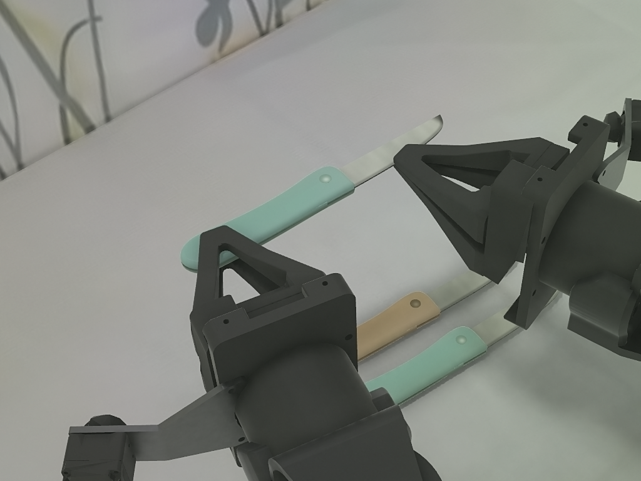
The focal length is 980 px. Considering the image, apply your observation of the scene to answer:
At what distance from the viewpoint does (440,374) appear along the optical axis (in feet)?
1.88

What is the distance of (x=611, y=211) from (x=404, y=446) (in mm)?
166

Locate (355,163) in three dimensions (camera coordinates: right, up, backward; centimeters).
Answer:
(1.9, 4.2, -53.5)

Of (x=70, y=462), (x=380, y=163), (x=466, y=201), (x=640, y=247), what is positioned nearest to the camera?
(x=70, y=462)

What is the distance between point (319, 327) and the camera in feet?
1.38

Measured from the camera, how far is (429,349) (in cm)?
58.5

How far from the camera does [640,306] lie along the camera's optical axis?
46.8 cm

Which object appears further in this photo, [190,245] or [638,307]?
[190,245]

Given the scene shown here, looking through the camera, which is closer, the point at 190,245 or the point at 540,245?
the point at 540,245

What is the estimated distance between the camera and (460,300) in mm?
613

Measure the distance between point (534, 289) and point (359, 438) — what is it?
0.15 metres

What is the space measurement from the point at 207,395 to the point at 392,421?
0.08 m

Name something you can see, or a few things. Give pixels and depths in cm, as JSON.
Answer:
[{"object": "tan folding knife", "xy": [415, 310], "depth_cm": 60.5}, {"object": "green folding knife", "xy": [327, 184], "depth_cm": 52.0}]

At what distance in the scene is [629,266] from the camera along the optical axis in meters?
0.45

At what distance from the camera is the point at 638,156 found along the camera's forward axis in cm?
53.8

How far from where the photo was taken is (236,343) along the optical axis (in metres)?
0.40

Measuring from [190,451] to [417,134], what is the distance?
220 millimetres

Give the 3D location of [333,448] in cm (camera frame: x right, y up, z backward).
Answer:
(0.5, -8.0, -37.8)
